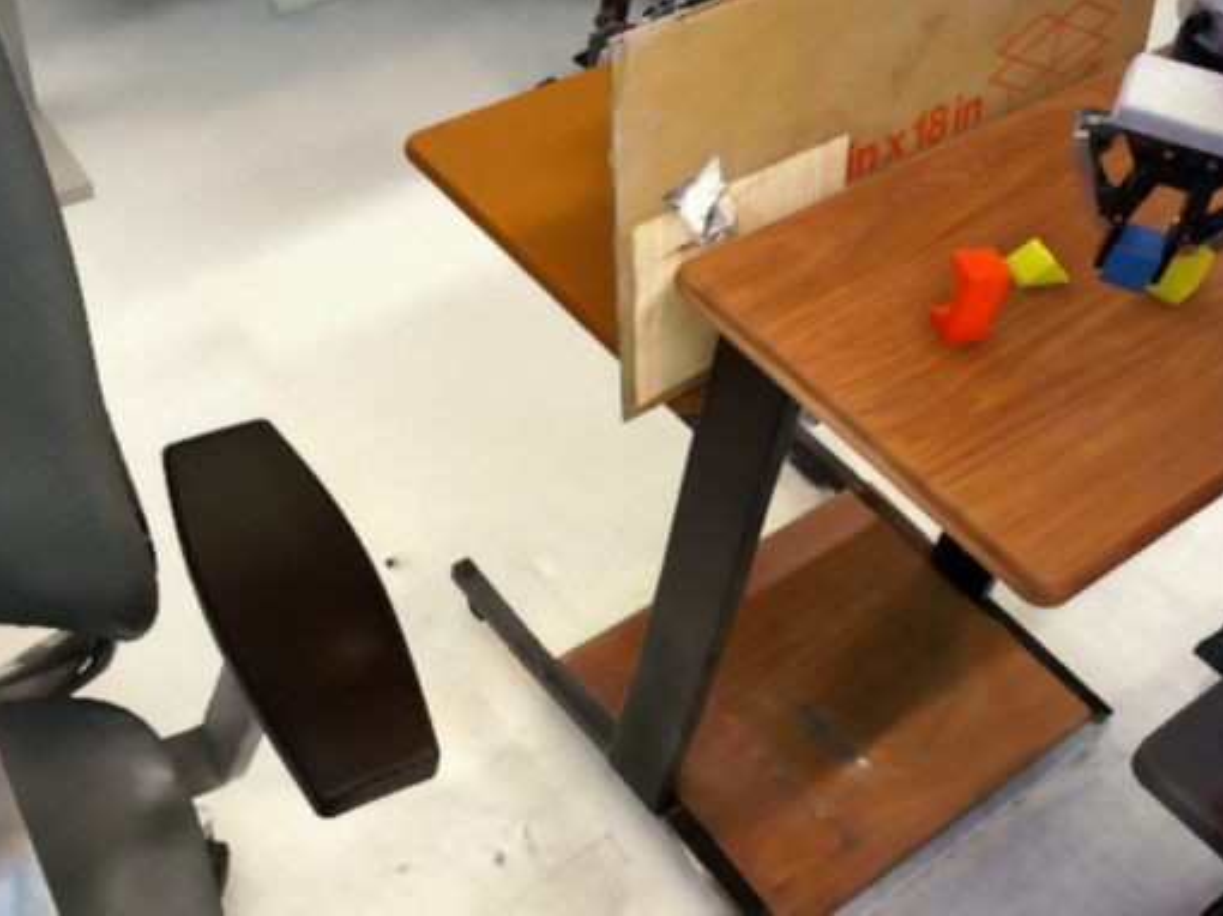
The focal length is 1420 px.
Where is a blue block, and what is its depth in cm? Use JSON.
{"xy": [1145, 243], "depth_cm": 91.6}
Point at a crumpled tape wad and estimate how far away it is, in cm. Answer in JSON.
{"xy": [708, 224], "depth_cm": 102.9}
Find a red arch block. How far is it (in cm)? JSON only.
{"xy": [984, 276], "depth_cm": 93.0}
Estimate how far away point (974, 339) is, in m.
0.97
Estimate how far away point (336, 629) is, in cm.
71.8
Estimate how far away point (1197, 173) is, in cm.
85.6
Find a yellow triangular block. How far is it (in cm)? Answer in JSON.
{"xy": [1037, 264], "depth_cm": 101.5}
